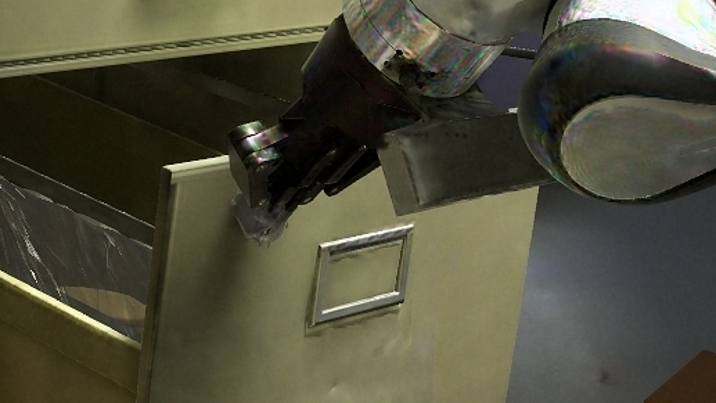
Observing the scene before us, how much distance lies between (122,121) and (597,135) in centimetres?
81.8

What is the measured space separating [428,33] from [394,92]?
0.047 m

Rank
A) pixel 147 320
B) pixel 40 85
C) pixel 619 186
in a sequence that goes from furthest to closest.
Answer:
pixel 40 85, pixel 147 320, pixel 619 186

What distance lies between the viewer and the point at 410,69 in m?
1.124

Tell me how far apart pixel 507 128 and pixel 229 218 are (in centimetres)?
20.3

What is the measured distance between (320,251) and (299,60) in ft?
1.152

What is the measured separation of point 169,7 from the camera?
1.457 meters

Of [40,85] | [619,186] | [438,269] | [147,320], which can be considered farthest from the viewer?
[40,85]

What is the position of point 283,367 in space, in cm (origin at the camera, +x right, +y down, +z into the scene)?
(-4.8, 10.6, 136.0)

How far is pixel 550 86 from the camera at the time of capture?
103.2cm

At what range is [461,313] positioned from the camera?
148.1cm

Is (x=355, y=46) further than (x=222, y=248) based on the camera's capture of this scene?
No

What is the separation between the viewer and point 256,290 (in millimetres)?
1319

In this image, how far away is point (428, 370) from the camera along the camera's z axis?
1.473 metres

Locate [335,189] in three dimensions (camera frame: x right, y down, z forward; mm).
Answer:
(-13, -7, 1268)

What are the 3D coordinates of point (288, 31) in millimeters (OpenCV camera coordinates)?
(-50, -124, 1550)

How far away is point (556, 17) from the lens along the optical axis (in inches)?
42.39

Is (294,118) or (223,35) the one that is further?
(223,35)

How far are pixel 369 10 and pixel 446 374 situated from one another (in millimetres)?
428

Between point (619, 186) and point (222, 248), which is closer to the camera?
point (619, 186)

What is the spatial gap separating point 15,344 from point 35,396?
3.7 cm

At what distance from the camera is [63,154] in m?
1.842

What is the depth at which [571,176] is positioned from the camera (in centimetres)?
104.8
